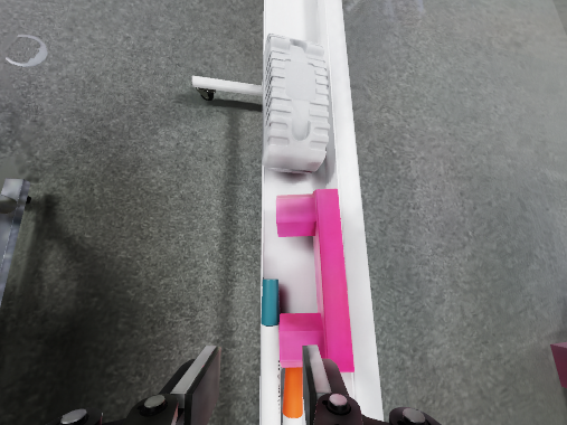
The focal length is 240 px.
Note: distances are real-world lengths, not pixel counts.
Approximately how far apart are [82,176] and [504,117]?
211.3 centimetres

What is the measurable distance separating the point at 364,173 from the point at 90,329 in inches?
44.55

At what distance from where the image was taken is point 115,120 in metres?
0.873

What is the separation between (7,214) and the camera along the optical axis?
0.652 m

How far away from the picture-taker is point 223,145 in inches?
37.27

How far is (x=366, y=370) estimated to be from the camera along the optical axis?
0.194 metres

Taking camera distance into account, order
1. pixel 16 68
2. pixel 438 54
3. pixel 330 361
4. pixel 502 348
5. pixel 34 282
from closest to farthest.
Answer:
pixel 330 361 → pixel 34 282 → pixel 16 68 → pixel 502 348 → pixel 438 54

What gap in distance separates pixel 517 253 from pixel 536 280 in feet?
0.497

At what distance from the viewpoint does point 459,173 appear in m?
1.207

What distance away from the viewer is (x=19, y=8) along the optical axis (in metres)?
0.890

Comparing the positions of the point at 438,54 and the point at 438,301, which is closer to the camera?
the point at 438,301

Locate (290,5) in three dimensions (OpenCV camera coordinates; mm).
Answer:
(8, -269, 309)

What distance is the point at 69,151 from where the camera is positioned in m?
0.812

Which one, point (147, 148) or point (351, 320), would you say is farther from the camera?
point (147, 148)

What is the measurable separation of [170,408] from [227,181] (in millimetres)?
885

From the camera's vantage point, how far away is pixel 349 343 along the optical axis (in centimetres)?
16.3

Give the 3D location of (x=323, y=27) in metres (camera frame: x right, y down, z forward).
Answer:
(0.049, -0.225, 0.289)
